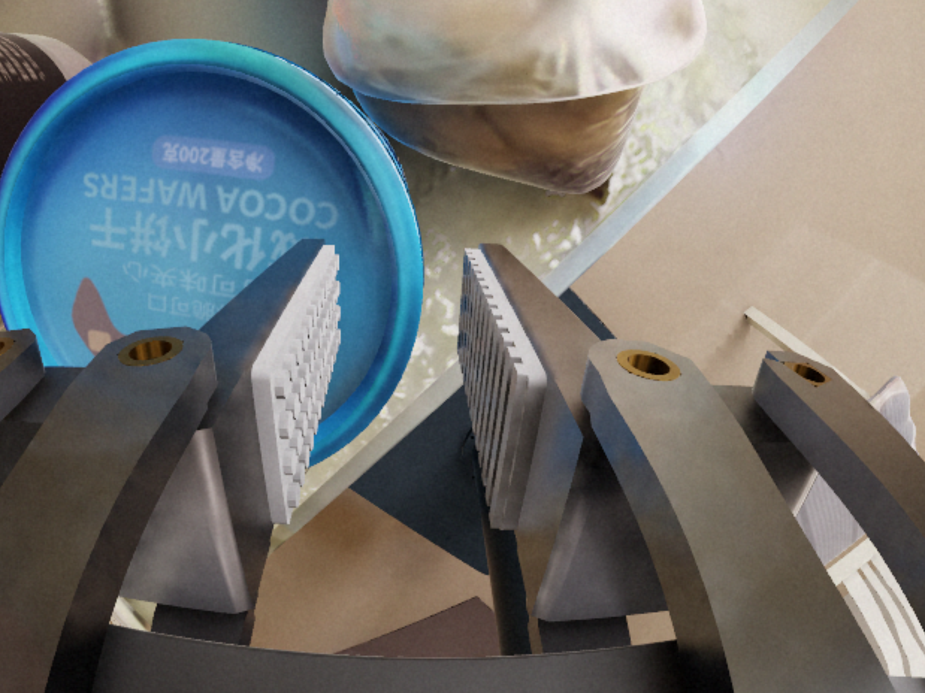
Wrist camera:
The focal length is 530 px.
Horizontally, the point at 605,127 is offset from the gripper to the right.
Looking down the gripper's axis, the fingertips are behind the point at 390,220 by 11 mm.
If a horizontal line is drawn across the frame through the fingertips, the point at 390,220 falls above it.
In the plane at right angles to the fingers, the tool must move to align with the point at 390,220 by 2 mm to the left and 14 mm up.
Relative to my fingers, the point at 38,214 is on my left.
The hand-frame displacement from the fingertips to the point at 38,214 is 93 mm to the left, 21 mm up and 18 mm forward.
